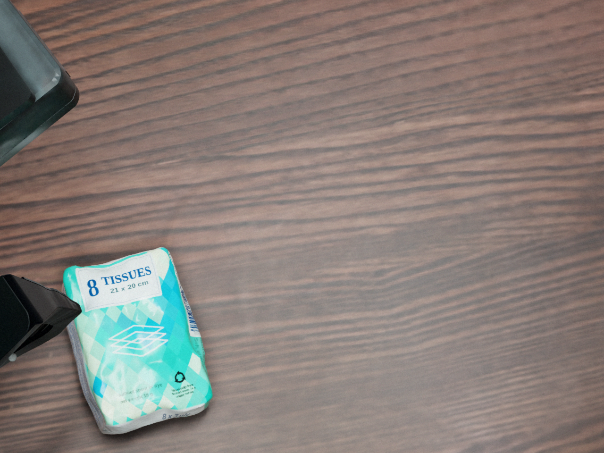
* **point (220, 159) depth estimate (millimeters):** 743
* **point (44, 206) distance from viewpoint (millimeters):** 725
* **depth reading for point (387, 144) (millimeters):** 754
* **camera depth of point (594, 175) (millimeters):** 759
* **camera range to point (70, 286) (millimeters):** 686
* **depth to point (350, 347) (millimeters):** 715
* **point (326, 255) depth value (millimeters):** 730
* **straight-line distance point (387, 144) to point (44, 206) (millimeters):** 169
